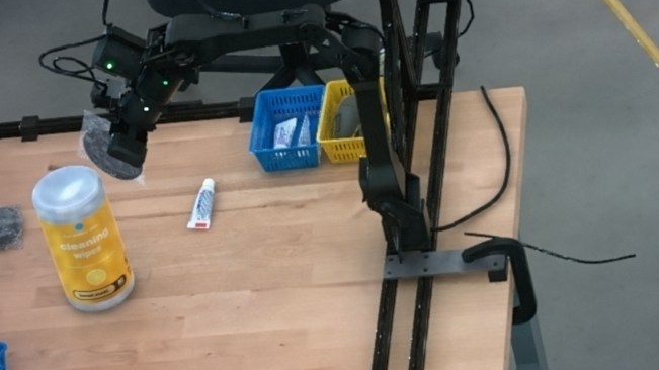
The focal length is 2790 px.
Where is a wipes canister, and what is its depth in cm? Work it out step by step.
Pixel: (80, 252)
Edges: (59, 169), (106, 309)
Span in pixels = sqrt((106 - 59)^2 + (309 - 169)^2) = 148 px
Real span ≈ 23.1 cm
Depth = focal length * real span / span in pixels = 2790 * 23.1 / 148 = 435.5 cm
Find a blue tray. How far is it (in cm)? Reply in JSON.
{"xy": [259, 137], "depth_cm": 448.6}
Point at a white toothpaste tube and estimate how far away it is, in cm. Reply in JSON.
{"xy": [201, 220], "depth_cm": 440.3}
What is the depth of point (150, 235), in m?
4.412
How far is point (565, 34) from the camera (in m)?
5.970
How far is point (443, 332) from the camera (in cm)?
411.7
